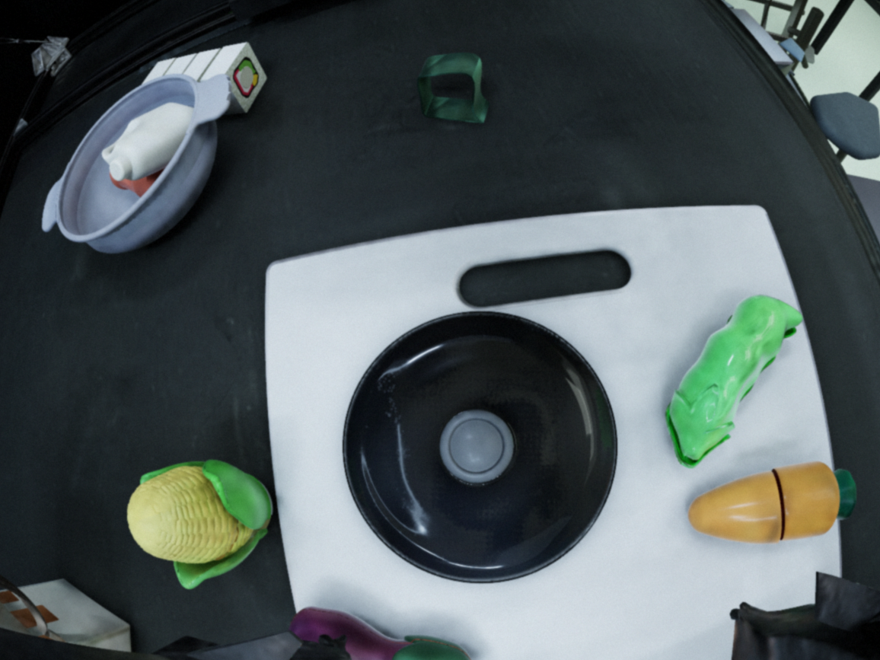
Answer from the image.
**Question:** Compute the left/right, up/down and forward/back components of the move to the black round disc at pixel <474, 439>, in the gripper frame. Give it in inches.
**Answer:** 0.5 inches to the left, 1.1 inches up and 3.9 inches forward.

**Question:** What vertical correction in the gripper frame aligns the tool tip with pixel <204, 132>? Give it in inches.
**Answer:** 7.4 inches up.

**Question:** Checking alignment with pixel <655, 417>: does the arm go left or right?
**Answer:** Right.

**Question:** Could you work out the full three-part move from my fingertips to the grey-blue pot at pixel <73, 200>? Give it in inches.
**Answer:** 10.8 inches to the left, 6.4 inches up and 4.3 inches forward.

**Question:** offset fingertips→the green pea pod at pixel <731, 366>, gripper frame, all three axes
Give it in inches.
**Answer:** 3.5 inches to the right, 2.1 inches up and 3.7 inches forward.

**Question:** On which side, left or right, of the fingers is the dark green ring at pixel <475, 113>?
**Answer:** Left.

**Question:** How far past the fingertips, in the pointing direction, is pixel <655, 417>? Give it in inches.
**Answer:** 4.9 inches.

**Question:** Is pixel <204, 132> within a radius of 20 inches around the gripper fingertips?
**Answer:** Yes.

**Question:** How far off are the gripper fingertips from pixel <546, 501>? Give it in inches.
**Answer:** 4.4 inches.

